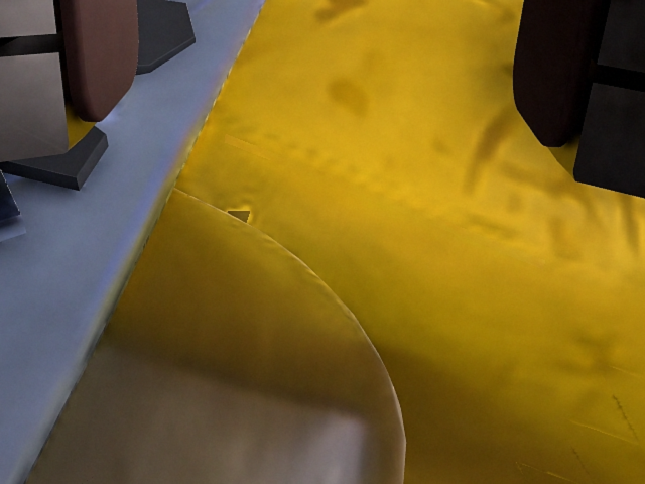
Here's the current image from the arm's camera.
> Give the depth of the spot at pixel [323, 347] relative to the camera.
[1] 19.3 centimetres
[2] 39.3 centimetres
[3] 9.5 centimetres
[1]
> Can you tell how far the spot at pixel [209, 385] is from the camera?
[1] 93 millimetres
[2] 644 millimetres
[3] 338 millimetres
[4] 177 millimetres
[4]
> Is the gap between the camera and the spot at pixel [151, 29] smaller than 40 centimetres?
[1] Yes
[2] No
[1]
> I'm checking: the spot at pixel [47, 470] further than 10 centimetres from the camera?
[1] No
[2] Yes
[2]
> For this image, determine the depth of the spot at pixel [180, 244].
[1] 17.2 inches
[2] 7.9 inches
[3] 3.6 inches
[2]
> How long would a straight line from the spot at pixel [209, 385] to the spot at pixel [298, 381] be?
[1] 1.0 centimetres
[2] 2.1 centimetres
[2]
